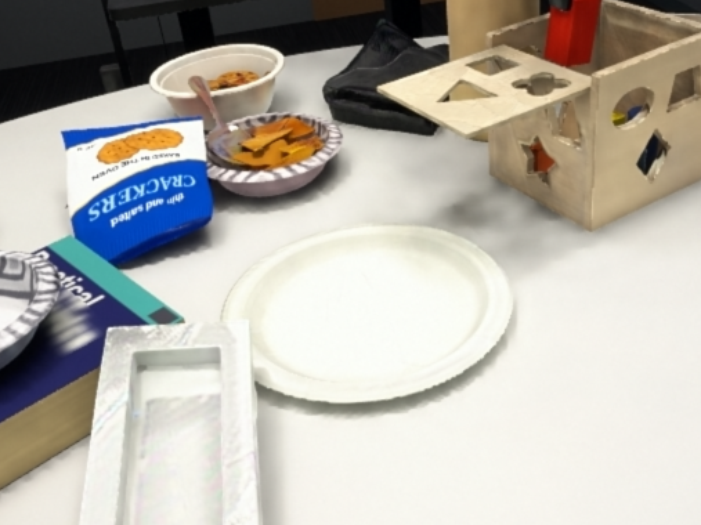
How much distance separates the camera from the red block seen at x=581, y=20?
68.8 centimeters

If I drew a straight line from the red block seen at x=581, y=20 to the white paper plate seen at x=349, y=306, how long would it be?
30.1 centimeters

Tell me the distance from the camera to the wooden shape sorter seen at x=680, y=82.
73.6 centimeters

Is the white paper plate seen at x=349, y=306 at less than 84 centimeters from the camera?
yes

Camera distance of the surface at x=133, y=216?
75.6 centimeters

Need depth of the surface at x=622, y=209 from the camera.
72.4 centimeters

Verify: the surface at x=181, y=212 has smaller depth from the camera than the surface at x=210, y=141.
yes

